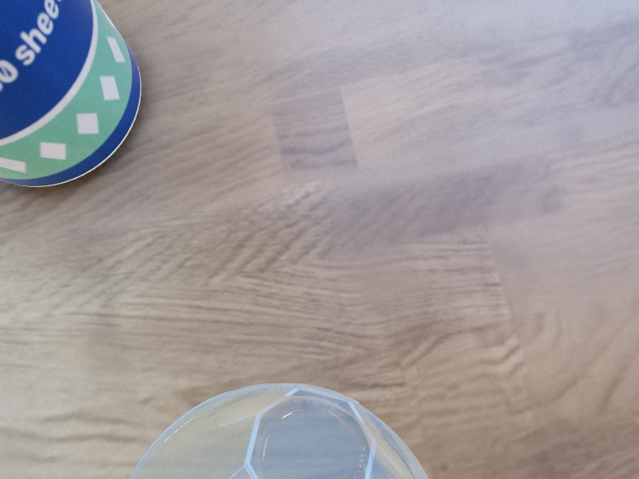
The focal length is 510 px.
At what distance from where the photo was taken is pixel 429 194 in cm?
26.9

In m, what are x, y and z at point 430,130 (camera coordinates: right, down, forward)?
(0.060, -0.058, 0.276)

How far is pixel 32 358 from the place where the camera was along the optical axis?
0.852 ft

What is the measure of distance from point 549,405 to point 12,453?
0.853 ft

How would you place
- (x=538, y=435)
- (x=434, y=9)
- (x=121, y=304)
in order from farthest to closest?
1. (x=434, y=9)
2. (x=121, y=304)
3. (x=538, y=435)

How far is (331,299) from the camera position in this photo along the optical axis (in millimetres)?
259

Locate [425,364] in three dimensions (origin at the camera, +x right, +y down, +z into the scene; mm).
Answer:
(52, 61, 251)

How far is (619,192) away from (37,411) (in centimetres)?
31.3

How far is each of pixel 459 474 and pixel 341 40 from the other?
0.233 metres

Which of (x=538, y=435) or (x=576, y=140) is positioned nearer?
(x=538, y=435)

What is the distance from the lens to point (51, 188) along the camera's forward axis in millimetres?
278

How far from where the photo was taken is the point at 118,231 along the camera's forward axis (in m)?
0.272

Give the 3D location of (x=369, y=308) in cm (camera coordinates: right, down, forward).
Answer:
(2.5, 3.5, 25.8)

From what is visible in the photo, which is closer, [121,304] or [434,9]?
[121,304]

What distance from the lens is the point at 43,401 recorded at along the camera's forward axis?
0.255 meters

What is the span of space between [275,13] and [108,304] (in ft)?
0.609

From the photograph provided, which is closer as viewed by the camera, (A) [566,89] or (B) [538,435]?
(B) [538,435]

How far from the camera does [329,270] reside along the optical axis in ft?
0.861

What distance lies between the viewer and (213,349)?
0.842 feet

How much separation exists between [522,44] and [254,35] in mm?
149

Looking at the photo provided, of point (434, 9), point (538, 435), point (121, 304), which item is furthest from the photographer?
point (434, 9)

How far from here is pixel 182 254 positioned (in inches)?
10.54

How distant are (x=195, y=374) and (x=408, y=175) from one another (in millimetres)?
149
